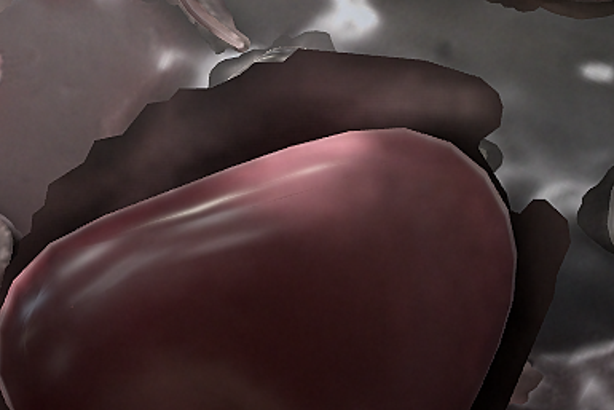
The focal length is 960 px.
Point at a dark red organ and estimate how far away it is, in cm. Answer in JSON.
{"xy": [271, 377], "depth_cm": 7.2}
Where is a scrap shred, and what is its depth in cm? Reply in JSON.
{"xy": [608, 216], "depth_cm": 29.4}
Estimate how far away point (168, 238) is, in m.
0.07
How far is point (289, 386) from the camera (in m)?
0.07
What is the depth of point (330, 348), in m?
0.07
